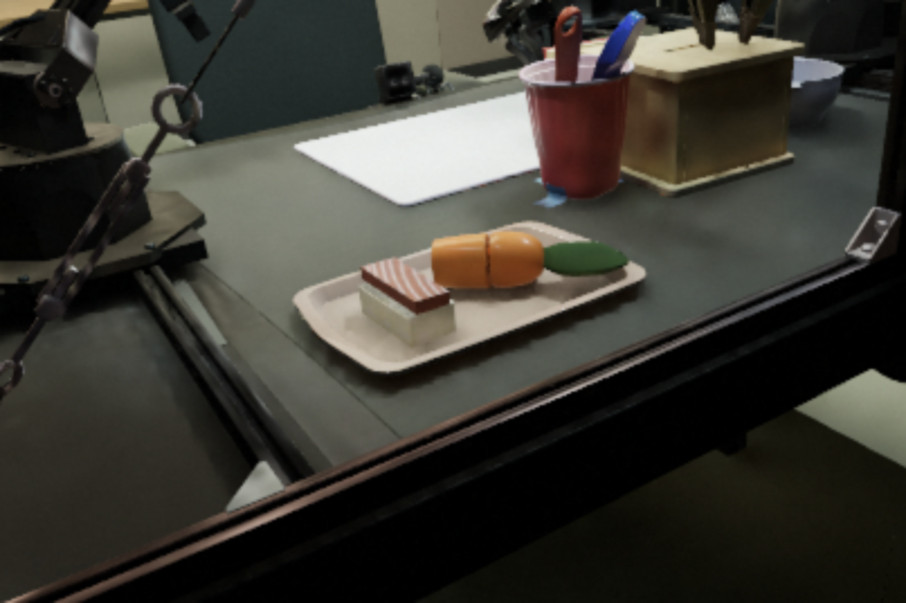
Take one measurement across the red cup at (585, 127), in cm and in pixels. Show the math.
Physical span ≈ 8.1 cm
Endpoints: (533, 134), (626, 123)
Span in the image = √((626 - 533)² + (134 - 123)²) = 94 px
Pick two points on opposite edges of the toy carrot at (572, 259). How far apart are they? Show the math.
Physical span ≈ 9.6 cm
Endpoints: (490, 259), (629, 259)
Span in the image = 629 - 490 = 139 px
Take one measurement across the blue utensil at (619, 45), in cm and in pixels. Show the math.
Physical span ≈ 5.8 cm
Endpoints: (603, 78), (637, 11)
Span in the image = √((637 - 603)² + (78 - 11)²) = 75 px
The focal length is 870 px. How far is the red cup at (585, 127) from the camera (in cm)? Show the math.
Distance = focal length × physical span / span in the image = 870 × 8.1 / 94 = 75.0 cm
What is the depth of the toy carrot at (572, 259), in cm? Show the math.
Distance = focal length × physical span / span in the image = 870 × 9.6 / 139 = 60.1 cm
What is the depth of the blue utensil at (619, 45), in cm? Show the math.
Distance = focal length × physical span / span in the image = 870 × 5.8 / 75 = 67.3 cm
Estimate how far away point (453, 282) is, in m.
0.616
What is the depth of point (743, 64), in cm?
75.0
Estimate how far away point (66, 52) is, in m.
0.636
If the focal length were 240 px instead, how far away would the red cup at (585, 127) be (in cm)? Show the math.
Distance = focal length × physical span / span in the image = 240 × 8.1 / 94 = 20.7 cm
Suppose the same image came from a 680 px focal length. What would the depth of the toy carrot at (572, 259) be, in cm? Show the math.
Distance = focal length × physical span / span in the image = 680 × 9.6 / 139 = 47.0 cm
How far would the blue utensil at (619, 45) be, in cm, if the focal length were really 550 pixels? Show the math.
Distance = focal length × physical span / span in the image = 550 × 5.8 / 75 = 42.5 cm
